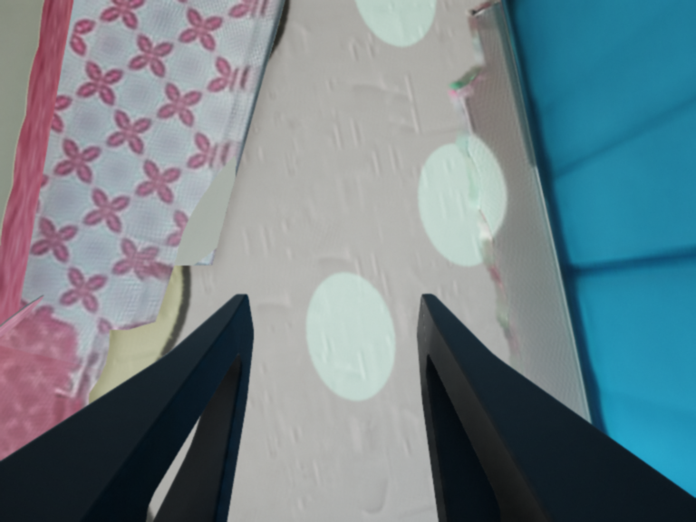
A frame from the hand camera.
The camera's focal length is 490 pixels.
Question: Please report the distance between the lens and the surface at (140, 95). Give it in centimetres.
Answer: 23.2

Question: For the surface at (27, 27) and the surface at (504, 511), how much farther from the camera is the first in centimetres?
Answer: 16.4

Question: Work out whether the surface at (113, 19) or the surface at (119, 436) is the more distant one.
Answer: surface at (113, 19)

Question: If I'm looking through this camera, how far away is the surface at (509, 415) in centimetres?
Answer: 6.8

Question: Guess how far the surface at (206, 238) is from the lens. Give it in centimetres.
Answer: 23.2

